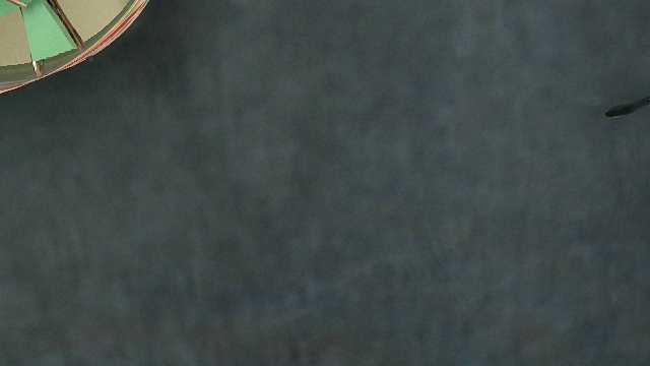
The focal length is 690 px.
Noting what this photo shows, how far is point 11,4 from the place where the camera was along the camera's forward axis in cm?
14.3

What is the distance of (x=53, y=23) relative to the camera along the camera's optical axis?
148 millimetres

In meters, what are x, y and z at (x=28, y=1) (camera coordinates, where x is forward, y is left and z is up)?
(0.144, 0.062, 0.038)

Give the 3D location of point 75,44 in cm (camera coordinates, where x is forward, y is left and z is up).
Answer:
(15.5, 5.6, 3.1)

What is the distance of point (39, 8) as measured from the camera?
146mm

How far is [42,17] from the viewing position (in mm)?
147

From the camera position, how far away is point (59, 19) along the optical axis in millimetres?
156

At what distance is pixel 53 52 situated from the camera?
0.15 meters

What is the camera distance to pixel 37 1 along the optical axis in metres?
0.15

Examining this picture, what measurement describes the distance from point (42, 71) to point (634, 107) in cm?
14.6

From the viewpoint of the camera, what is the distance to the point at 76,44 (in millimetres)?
155

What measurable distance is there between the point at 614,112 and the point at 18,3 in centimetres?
14.0

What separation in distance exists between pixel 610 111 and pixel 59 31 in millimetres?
132

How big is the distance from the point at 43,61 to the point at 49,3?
0.02 m

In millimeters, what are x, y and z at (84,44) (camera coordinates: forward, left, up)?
(164, 57, 33)

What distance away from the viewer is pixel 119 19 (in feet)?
0.40
